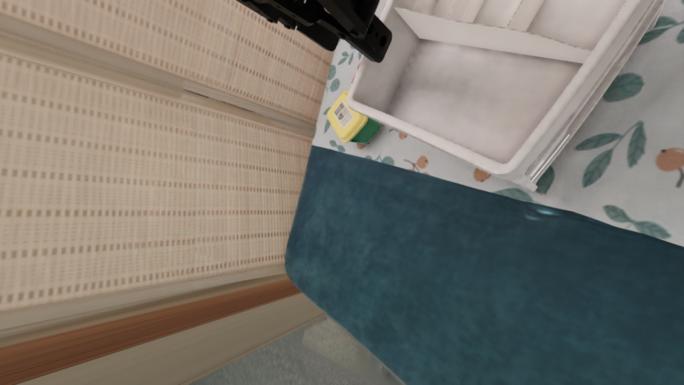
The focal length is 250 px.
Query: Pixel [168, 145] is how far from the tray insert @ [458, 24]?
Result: That's roughly 64.3 cm.
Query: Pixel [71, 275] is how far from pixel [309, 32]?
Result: That's roughly 58.9 cm.
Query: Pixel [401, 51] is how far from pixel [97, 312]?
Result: That's roughly 65.6 cm.
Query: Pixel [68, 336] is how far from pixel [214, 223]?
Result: That's roughly 31.0 cm.
